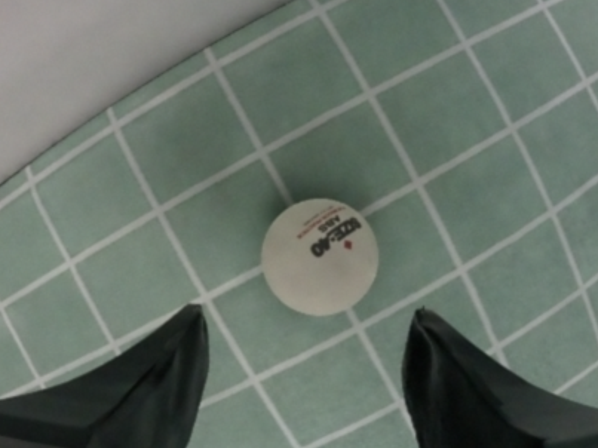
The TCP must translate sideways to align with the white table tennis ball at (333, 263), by 0.6 cm right.
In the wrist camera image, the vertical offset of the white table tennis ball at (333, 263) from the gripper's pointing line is 1.0 cm up.
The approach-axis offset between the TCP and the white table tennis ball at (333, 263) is 2.3 cm.
